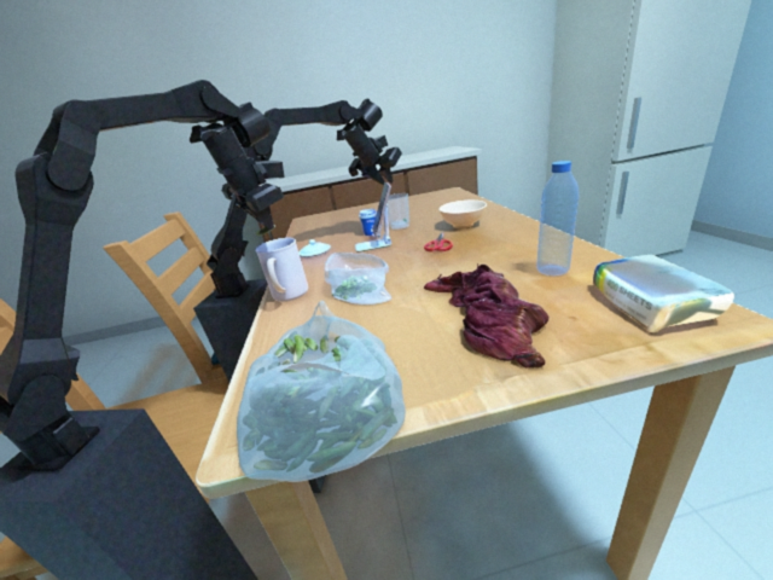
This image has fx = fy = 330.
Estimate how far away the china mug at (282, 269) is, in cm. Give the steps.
True size ≈ 15.2 cm
Edges: (274, 239), (291, 300)
Apparent size = sqrt((291 - 274)^2 + (300 - 239)^2) = 63 px
Distance = focal length * true size / apparent size = 330 * 15.2 / 63 = 79.6 cm
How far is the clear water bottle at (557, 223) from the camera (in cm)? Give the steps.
True size ≈ 19.6 cm
Edges: (553, 275), (562, 172)
Apparent size = sqrt((562 - 553)^2 + (275 - 172)^2) = 103 px
Distance = focal length * true size / apparent size = 330 * 19.6 / 103 = 62.8 cm
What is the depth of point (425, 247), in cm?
90.4
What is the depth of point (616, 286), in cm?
53.3
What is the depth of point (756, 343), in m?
0.433
